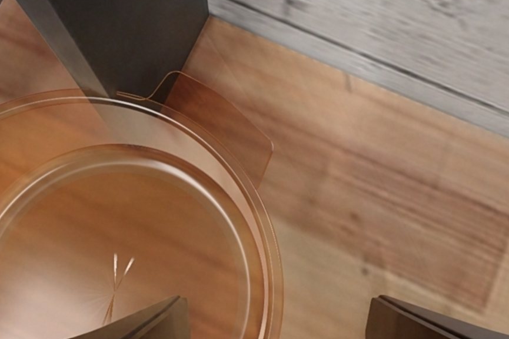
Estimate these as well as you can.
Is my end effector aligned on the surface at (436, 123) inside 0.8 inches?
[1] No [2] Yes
1
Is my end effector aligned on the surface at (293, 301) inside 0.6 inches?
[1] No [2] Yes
1
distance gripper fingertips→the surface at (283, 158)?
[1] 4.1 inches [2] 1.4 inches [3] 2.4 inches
3
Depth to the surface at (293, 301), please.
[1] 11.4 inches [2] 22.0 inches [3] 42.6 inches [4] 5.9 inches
4
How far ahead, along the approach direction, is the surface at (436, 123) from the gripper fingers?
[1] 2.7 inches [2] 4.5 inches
1
